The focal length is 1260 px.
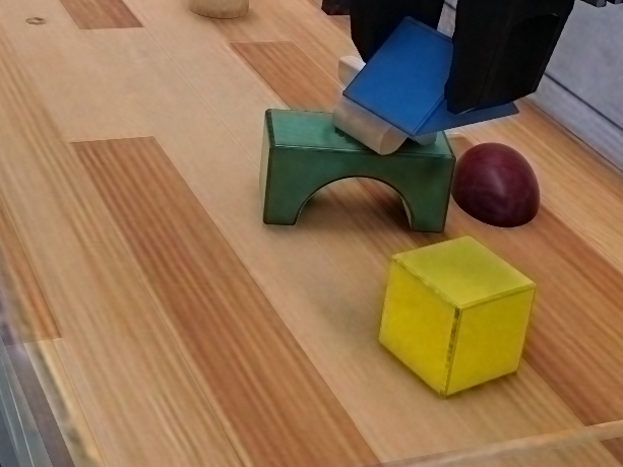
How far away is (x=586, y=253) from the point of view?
1.364 ft

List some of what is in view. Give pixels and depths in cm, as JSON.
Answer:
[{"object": "green arch block", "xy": [288, 168], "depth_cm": 39.9}, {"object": "dark red egg", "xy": [503, 172], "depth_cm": 43.1}, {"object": "yellow cube", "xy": [477, 327], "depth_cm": 32.9}]

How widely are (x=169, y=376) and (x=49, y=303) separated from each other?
1.85 inches

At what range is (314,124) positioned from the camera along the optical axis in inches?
16.22

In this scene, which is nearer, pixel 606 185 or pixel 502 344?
pixel 502 344

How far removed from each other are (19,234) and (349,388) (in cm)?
11.9

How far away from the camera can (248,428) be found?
0.32 meters

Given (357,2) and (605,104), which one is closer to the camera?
(357,2)

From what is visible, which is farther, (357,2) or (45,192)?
(45,192)

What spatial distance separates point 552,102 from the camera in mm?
515

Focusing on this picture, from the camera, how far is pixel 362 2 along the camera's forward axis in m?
0.33

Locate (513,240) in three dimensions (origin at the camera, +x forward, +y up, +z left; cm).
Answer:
(41.8, -0.2, -6.8)

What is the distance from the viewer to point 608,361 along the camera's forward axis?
0.36 metres

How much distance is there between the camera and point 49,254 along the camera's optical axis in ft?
1.24

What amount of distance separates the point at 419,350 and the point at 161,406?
70 mm

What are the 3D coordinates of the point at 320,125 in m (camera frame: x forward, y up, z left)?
(0.412, 0.035, -0.003)

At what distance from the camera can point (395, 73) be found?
1.070ft

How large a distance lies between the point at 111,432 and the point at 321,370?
6.1cm
